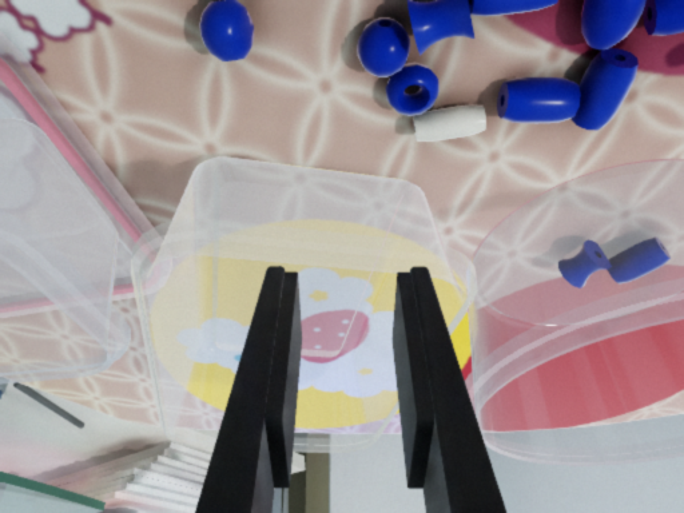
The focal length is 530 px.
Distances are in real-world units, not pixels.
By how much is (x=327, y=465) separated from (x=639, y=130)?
109.4cm

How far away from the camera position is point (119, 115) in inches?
7.29

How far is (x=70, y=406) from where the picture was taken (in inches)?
25.19

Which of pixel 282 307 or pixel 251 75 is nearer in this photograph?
pixel 282 307

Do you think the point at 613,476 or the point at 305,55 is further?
the point at 613,476

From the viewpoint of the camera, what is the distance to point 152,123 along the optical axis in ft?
0.62

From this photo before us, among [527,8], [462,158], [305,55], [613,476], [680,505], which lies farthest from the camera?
[613,476]

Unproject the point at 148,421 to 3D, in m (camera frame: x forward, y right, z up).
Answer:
(0.400, -0.145, -0.124)

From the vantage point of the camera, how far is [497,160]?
0.678 ft

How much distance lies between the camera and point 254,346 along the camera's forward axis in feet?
0.34

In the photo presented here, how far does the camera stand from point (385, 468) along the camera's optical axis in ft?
3.98

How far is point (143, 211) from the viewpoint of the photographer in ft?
0.73

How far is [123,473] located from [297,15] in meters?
0.72

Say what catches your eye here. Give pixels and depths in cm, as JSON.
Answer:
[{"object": "white cylinder", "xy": [456, 126], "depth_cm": 18.0}, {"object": "round blue toy", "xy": [225, 40], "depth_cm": 14.7}]

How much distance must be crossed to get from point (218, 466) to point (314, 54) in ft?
0.43

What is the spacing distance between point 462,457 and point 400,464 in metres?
1.24

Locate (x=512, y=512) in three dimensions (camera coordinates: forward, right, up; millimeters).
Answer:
(1383, 441, -662)

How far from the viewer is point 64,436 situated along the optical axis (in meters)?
0.71
